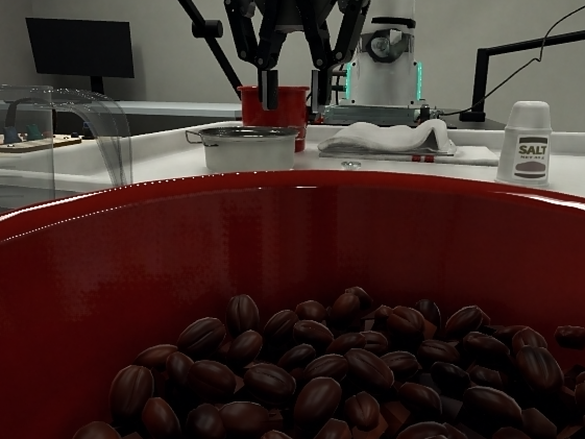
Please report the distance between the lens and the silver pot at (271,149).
419mm

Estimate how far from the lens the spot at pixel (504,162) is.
383mm

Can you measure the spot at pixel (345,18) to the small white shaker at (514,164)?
189mm

